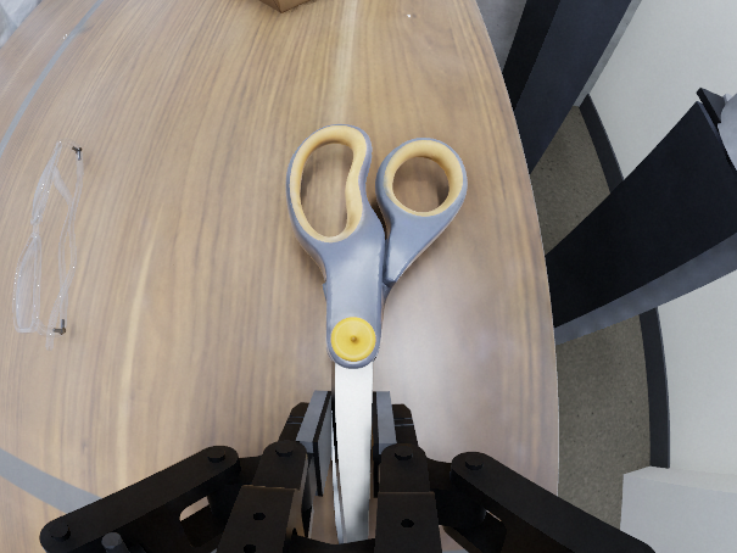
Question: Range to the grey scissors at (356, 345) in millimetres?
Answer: 129 mm.

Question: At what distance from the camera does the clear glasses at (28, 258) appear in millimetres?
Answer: 150 mm.

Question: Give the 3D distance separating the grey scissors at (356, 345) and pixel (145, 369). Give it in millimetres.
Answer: 116 mm.

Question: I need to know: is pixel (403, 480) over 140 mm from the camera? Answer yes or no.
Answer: No.

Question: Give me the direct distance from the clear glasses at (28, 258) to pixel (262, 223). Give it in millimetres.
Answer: 149 mm.

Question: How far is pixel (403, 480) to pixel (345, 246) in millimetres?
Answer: 91 mm.

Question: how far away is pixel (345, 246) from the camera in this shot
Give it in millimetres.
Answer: 144 mm.

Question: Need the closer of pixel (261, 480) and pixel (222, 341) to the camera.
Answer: Pixel (261, 480).

